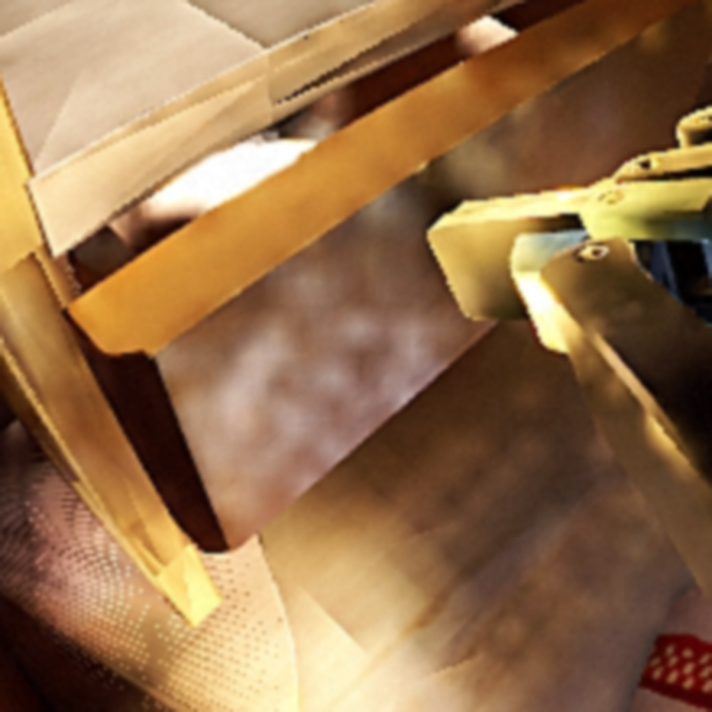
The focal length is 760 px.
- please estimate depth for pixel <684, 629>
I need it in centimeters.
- 29.7 cm
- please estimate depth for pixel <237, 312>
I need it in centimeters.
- 11.6 cm
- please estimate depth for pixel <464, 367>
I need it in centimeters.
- 39.3 cm
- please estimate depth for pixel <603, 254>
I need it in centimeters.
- 9.4 cm
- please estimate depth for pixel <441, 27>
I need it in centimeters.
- 16.0 cm
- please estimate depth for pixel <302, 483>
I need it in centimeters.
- 17.7 cm
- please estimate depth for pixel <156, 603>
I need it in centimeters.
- 30.3 cm
